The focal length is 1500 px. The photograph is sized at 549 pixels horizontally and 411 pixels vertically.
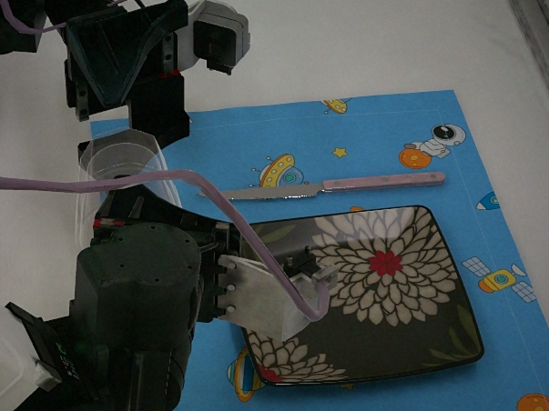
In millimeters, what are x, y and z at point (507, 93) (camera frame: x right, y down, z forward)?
(236, -114, 1525)

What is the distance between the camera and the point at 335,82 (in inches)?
60.34

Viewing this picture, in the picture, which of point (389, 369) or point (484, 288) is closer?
point (389, 369)

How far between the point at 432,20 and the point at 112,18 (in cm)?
51.1

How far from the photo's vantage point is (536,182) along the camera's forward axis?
1.427 metres

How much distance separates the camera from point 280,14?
63.68 inches

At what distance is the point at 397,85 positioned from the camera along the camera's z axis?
153.0cm

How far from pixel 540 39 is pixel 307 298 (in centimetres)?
68.1

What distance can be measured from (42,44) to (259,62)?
0.228 metres

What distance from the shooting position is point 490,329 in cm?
128.5

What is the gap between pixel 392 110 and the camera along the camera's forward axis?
149.8cm

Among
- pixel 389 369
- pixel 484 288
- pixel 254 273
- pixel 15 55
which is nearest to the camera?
pixel 254 273

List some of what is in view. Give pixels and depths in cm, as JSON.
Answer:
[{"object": "knife", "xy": [380, 184], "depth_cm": 140.7}]

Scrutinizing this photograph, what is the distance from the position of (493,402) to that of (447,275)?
0.420ft

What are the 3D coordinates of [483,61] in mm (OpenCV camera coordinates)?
(218, -150, 1563)

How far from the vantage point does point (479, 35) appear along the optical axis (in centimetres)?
159.7

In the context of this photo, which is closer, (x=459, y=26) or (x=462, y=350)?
(x=462, y=350)

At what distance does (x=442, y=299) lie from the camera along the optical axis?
1290 millimetres
